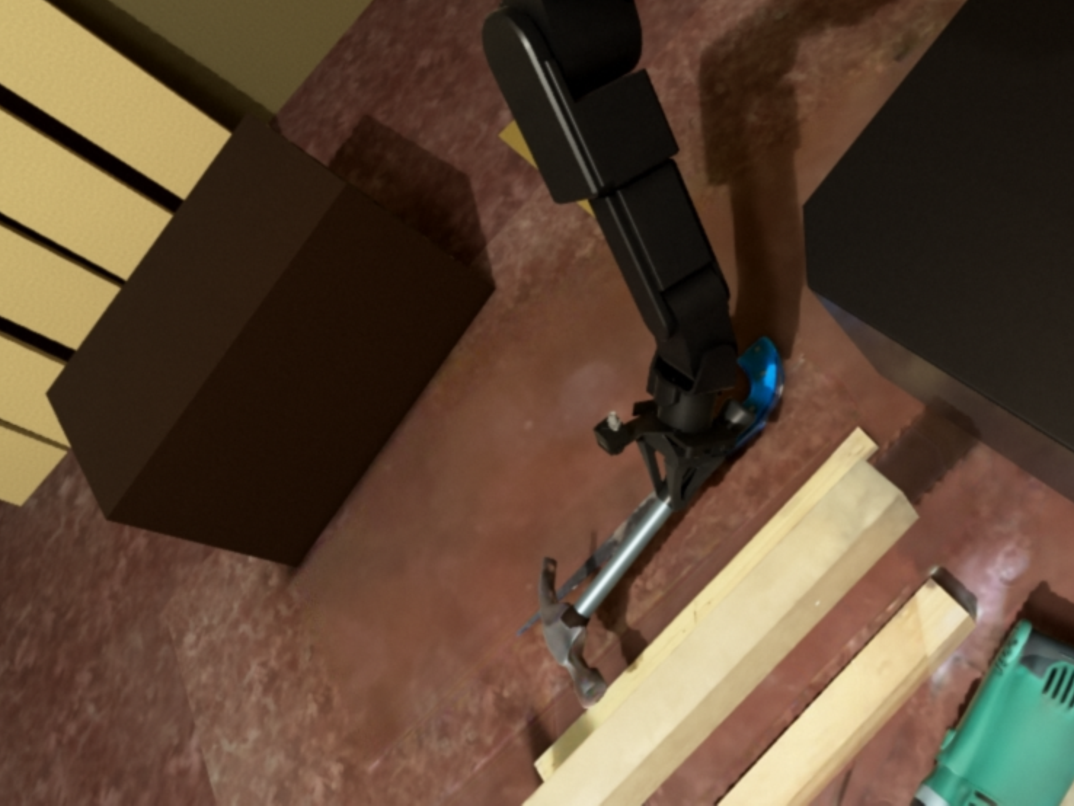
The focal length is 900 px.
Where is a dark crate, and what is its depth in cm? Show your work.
Pixel: (272, 303)
Edges: (137, 527), (372, 199)
Size in pixels = sqrt((372 - 137)**2 + (527 - 199)**2) = 403 px
True size ~ 53.5 cm
Depth = focal length * true size / size in pixels = 900 * 53.5 / 403 = 119.5 cm
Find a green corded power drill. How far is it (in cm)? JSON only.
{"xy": [1051, 701], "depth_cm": 70.5}
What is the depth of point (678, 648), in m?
0.59
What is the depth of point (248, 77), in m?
1.91
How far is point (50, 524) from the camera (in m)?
1.82
